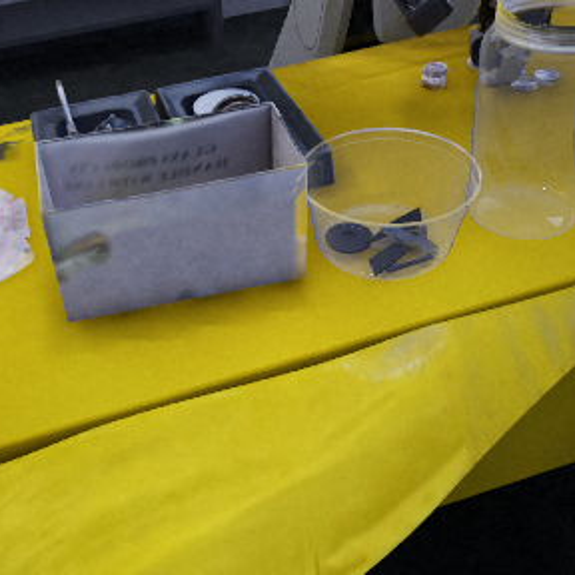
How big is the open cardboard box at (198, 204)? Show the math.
Real span ≈ 18.6 cm
Opposite edges: (46, 233), (307, 184)
Apparent span = √((307 - 46)² + (233 - 184)²) = 266 px
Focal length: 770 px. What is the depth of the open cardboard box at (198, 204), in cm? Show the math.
Distance from the camera = focal length × real span / apparent span = 770 × 18.6 / 266 = 53.8 cm
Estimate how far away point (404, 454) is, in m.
0.521
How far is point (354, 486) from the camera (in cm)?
51.0
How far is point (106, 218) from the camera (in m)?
0.528
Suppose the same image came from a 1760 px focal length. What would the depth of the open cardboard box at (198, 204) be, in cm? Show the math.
Distance from the camera = focal length × real span / apparent span = 1760 × 18.6 / 266 = 123.1 cm
